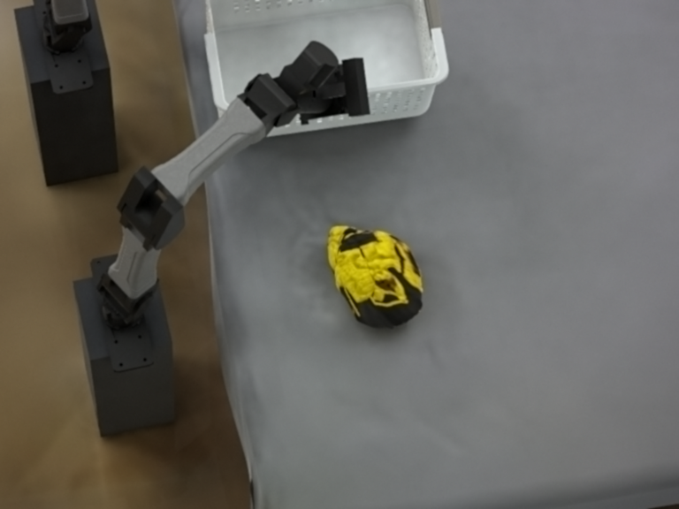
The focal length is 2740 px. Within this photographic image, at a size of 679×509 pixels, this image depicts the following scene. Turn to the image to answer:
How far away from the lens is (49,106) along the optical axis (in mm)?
4797

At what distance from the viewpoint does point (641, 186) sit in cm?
466.9

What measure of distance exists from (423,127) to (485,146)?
0.362 feet

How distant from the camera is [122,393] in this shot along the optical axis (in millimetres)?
4793

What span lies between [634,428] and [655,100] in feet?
1.913

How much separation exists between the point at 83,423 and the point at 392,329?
2.590 feet

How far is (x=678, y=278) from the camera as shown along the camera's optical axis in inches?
182.04

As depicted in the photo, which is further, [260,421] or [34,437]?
[34,437]

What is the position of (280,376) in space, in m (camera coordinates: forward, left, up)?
(4.538, 0.097, -0.203)

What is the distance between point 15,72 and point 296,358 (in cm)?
104.8

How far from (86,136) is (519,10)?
835 millimetres

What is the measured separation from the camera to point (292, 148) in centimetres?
465.7

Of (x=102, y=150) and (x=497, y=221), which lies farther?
(x=102, y=150)

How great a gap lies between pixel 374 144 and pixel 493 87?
0.233 meters

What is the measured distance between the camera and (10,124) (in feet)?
17.183

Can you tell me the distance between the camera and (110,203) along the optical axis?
17.063 feet

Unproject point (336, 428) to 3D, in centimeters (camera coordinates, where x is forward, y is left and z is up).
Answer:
(451.7, 0.5, -28.7)

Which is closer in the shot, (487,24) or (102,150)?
(487,24)

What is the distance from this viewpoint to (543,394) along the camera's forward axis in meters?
4.552

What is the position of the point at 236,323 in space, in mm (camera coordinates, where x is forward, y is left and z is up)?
(4568, 172, -116)

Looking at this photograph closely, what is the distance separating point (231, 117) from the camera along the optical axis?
4.181 m
